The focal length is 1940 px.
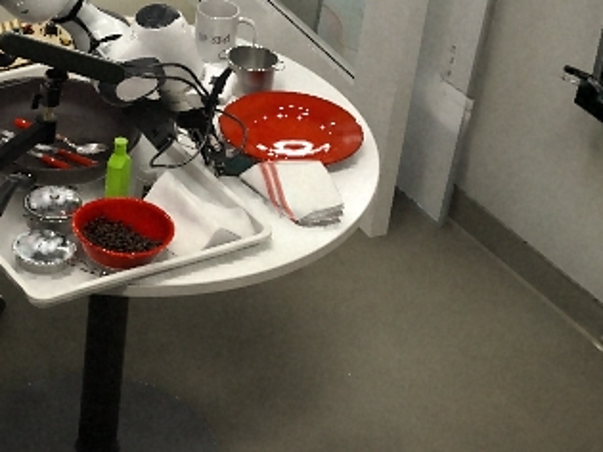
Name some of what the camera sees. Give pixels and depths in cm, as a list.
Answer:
- green bottle (117,179): 316.2 cm
- silver cookware (69,202): 310.3 cm
- white towel (305,200): 322.8 cm

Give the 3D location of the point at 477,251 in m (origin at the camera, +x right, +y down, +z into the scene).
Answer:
(0.411, 0.060, 4.574)

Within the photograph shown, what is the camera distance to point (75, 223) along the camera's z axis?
304.2 centimetres

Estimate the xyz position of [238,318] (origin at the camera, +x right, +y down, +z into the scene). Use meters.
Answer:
(-0.137, 0.202, 4.233)

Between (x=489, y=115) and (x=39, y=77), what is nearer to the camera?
(x=39, y=77)

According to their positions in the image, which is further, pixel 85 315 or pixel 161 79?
pixel 85 315

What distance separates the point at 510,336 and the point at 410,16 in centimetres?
73.5

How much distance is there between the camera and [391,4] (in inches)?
168.63

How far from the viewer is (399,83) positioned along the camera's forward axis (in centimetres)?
433.3

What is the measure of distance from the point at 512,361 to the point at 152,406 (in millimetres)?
819

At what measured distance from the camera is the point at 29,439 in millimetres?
3781

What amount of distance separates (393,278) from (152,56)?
146.7 cm

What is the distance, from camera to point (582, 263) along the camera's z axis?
430.6cm

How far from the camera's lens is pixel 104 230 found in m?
3.077

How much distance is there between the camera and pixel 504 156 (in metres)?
4.448

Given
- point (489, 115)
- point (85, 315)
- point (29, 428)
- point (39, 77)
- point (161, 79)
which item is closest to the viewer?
point (161, 79)

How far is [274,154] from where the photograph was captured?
3404 millimetres

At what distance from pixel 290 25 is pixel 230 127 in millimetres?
1304
